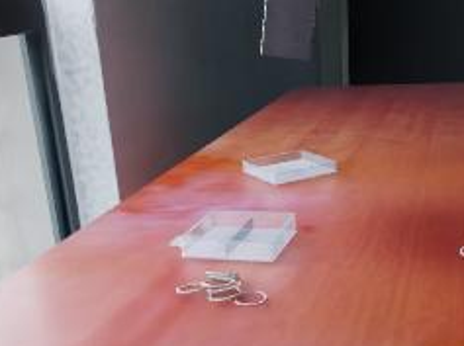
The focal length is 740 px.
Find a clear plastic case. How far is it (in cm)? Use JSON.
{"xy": [228, 237], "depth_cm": 52.7}
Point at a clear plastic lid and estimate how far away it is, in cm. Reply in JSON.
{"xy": [277, 165], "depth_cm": 73.6}
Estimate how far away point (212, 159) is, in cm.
78.7
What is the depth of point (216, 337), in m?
0.392
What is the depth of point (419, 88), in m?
1.156
